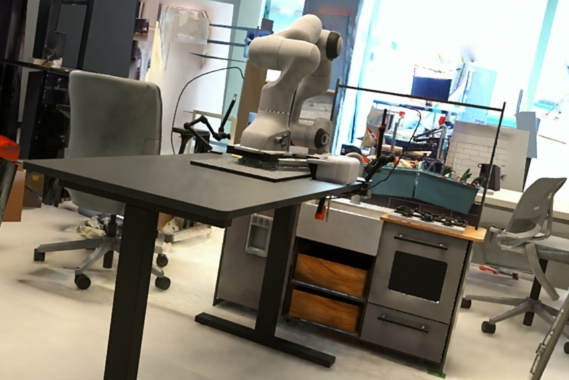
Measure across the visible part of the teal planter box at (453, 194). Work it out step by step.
True span ≈ 24.0 cm
Edge pixels: (417, 183), (474, 200)
Apparent span = √((474 − 417)² + (200 − 183)²) = 59 px
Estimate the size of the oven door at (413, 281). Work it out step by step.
True span ≈ 34.8 cm
Edge pixels: (407, 312), (426, 229)
Apparent span = √((426 − 407)² + (312 − 229)²) = 85 px
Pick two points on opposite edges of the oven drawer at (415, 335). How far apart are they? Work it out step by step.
True span ≈ 32.9 cm
Edge pixels: (364, 321), (444, 343)
Apparent span = √((444 − 364)² + (343 − 321)²) = 83 px
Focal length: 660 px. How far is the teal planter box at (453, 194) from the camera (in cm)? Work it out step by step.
Distance = focal length × true span ÷ apparent span = 660 × 24.0 ÷ 59 = 268.5 cm
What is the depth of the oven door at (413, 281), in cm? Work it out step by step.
Distance = focal length × true span ÷ apparent span = 660 × 34.8 ÷ 85 = 270.2 cm
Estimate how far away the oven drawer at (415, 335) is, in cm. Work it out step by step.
Distance = focal length × true span ÷ apparent span = 660 × 32.9 ÷ 83 = 261.6 cm
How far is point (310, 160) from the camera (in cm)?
219.8
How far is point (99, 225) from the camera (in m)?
4.22
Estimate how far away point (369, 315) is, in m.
2.74
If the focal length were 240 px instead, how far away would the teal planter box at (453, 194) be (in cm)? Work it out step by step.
Distance = focal length × true span ÷ apparent span = 240 × 24.0 ÷ 59 = 97.6 cm
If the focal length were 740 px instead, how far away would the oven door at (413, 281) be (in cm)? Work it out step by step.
Distance = focal length × true span ÷ apparent span = 740 × 34.8 ÷ 85 = 303.0 cm
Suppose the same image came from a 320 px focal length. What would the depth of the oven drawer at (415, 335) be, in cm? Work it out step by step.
Distance = focal length × true span ÷ apparent span = 320 × 32.9 ÷ 83 = 126.8 cm
